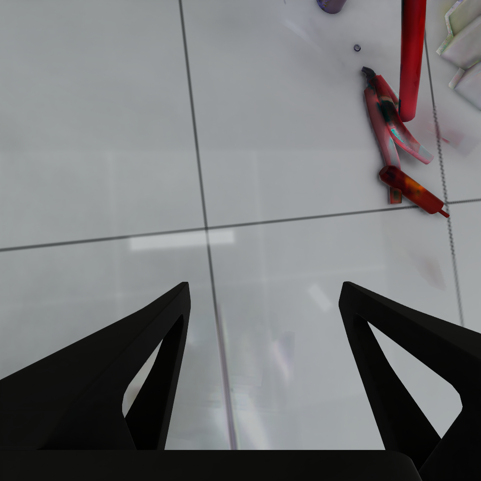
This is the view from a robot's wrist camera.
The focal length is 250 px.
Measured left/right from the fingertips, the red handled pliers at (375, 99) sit 200 mm right.
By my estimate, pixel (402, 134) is 380 mm from the camera.
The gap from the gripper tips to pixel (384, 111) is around 414 mm.
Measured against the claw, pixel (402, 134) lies right.
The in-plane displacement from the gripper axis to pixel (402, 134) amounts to 237 mm right and 45 mm up.
